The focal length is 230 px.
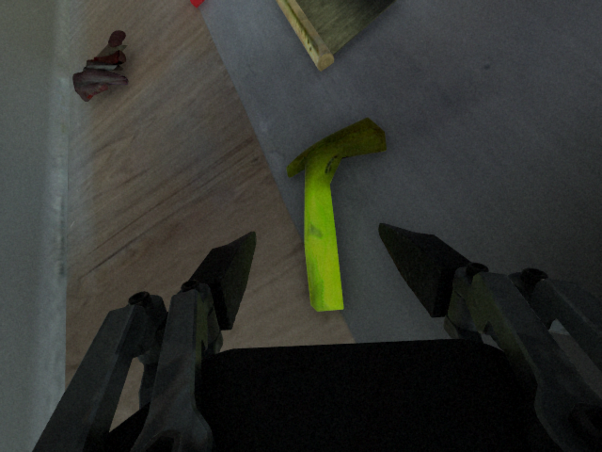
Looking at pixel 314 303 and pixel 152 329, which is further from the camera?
pixel 314 303

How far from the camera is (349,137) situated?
173 mm

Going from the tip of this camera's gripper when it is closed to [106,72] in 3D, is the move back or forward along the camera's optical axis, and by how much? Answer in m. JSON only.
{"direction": "forward", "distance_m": 0.228}

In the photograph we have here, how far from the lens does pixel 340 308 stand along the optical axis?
156 mm

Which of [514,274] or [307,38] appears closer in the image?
[514,274]

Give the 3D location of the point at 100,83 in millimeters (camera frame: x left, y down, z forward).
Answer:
(317, -225, 358)

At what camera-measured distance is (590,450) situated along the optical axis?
0.084ft

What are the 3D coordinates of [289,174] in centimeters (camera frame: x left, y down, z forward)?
(1.0, -4.5, 19.9)

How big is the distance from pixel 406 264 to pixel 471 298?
38 millimetres

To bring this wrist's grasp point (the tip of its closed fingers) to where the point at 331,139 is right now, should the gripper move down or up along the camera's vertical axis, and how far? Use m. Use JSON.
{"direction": "up", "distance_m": 0.069}

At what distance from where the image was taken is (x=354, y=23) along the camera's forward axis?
8.36 inches

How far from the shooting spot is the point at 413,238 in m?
0.095

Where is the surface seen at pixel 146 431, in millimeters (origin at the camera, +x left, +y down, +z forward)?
(20, 27, 30)

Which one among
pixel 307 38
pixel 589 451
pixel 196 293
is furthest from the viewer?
pixel 307 38

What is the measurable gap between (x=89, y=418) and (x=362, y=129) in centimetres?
18.8

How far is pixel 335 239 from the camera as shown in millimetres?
164

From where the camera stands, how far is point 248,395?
0.129ft

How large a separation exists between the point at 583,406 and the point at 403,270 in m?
0.075

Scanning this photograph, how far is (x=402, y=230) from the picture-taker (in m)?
0.109

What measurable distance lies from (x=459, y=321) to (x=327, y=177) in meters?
0.125

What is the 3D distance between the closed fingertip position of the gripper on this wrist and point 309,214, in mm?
33

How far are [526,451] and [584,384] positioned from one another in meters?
0.013

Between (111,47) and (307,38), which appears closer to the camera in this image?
(307,38)

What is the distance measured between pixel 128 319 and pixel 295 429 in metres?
0.041

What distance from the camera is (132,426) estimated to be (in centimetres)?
3.6

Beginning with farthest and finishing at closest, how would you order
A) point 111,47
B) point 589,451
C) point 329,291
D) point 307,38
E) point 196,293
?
point 111,47 → point 307,38 → point 329,291 → point 196,293 → point 589,451

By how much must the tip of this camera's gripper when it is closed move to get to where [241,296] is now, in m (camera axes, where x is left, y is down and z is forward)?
(0.035, 0.028, -0.040)
